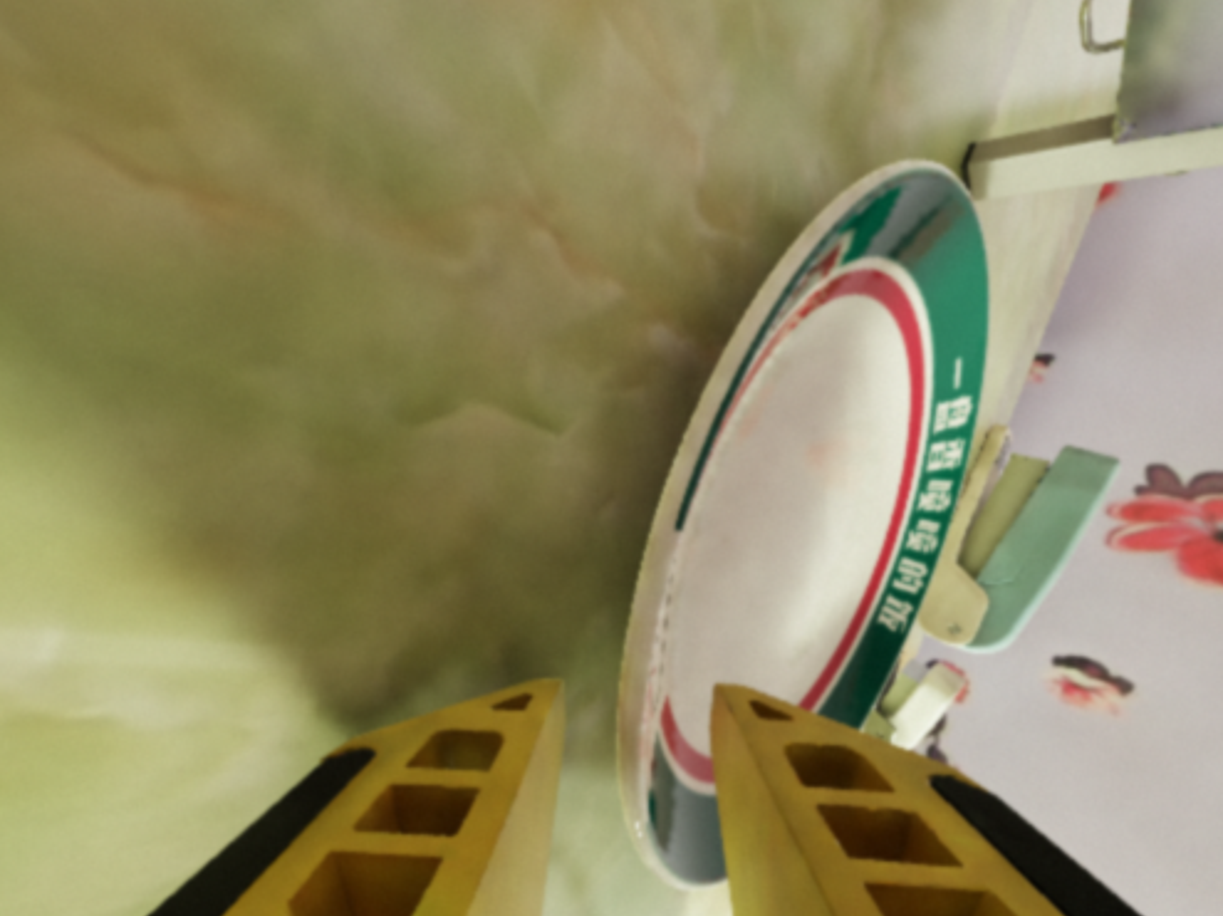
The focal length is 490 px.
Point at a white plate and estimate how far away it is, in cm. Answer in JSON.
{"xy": [855, 474], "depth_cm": 17.4}
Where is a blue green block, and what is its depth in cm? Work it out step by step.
Pixel: (1026, 558)
Edge pixels: (973, 652), (1049, 461)
Size in pixels = sqrt((1049 - 973)^2 + (652 - 461)^2) = 206 px
True size: about 13.4 cm
Depth = focal length * true size / size in pixels = 490 * 13.4 / 206 = 31.9 cm
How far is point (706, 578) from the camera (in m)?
0.12
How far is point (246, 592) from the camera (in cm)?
6.2
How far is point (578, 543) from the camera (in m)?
0.10
